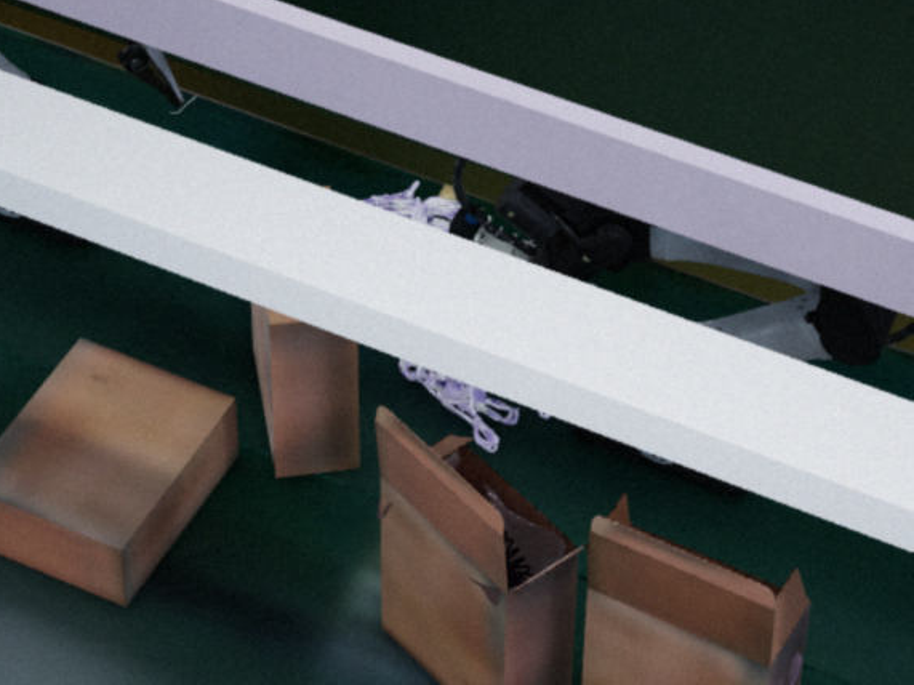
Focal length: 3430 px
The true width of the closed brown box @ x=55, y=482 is 0.21 m.
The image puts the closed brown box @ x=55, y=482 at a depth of 3.47 m.
